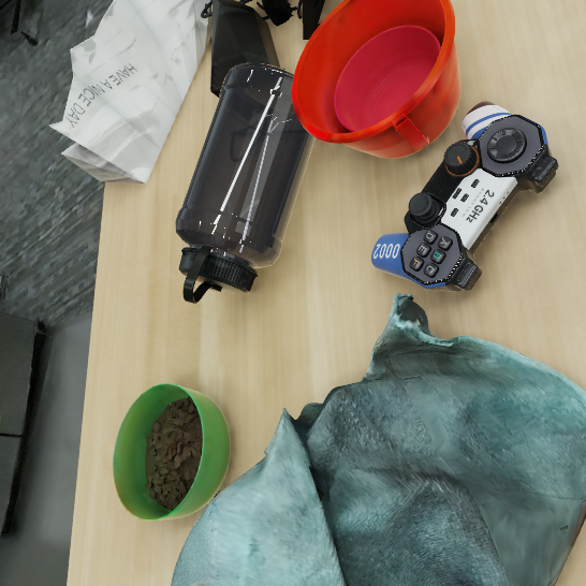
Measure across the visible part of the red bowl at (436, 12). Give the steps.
Actual size: about 14.1 cm
Edge pixels: (294, 74), (458, 59)
Size in the image = sqrt((458 - 294)^2 + (74 - 59)^2) = 165 px
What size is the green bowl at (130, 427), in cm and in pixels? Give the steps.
Actual size: about 12.0 cm
Edge pixels: (171, 383), (171, 519)
Size in the image = 519 - 383 = 136 px
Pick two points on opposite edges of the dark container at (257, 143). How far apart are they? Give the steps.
Actual size: about 17.2 cm
Edge pixels: (221, 255), (282, 68)
Size in the image = sqrt((282 - 221)^2 + (255 - 68)^2) = 197 px
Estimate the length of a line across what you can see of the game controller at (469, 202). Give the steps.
Actual size: about 13.9 cm
Edge pixels: (414, 281), (529, 119)
Size in the image = sqrt((529 - 414)^2 + (281 - 119)^2) = 199 px
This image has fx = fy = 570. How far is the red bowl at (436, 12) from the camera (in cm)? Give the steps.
Distance from the camera = focal length * actual size / size in the image = 570 * 14.1 / 165 = 48.7 cm
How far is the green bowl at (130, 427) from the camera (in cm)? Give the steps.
Distance from the camera = focal length * actual size / size in the image = 570 * 12.0 / 136 = 50.3 cm
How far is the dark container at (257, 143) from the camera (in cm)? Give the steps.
Distance from the camera = focal length * actual size / size in the image = 570 * 17.2 / 197 = 49.8 cm
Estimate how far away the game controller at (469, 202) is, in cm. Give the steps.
Distance from the camera = focal length * actual size / size in the image = 570 * 13.9 / 199 = 39.8 cm
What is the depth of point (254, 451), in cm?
50.7
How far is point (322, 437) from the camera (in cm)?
37.1
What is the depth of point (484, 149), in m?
0.41
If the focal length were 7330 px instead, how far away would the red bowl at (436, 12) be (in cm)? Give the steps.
Distance from the camera = focal length * actual size / size in the image = 7330 * 14.1 / 165 = 626.4 cm
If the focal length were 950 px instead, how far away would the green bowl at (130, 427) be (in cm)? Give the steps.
Distance from the camera = focal length * actual size / size in the image = 950 * 12.0 / 136 = 83.8 cm
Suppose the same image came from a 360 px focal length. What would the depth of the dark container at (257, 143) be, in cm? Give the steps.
Distance from the camera = focal length * actual size / size in the image = 360 * 17.2 / 197 = 31.4 cm
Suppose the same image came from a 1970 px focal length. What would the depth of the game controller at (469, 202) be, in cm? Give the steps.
Distance from the camera = focal length * actual size / size in the image = 1970 * 13.9 / 199 = 137.6 cm
